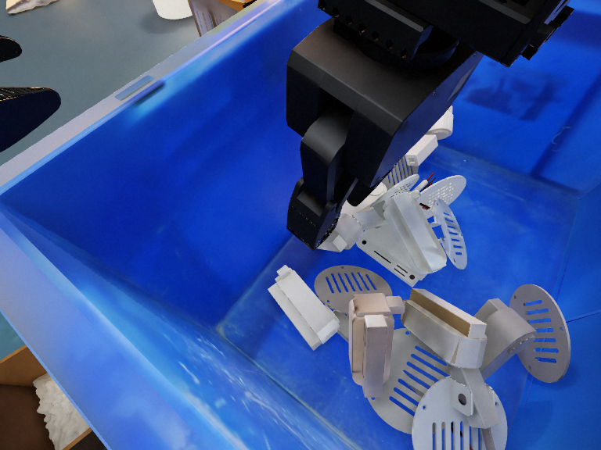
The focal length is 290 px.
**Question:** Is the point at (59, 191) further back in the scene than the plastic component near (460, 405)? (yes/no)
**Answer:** No.

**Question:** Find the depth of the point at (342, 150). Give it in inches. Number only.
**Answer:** 5.1

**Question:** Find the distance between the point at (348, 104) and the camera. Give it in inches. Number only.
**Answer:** 4.4

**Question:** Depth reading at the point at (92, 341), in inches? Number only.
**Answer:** 3.1

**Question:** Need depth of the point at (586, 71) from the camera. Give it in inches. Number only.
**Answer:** 10.2

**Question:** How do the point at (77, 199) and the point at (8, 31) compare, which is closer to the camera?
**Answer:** point at (77, 199)

